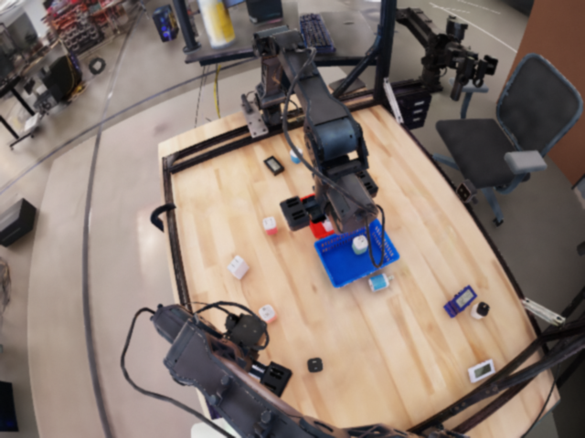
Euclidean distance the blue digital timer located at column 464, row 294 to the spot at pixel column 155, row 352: 61.3 inches.
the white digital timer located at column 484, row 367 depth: 17.2 inches.
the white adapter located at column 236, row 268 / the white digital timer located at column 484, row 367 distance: 23.0 inches.
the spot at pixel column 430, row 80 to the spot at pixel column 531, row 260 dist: 55.5 inches.
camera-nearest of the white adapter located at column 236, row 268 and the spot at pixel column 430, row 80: The white adapter located at column 236, row 268.
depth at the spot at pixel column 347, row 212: 14.9 inches.
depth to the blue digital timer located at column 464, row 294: 19.5 inches.
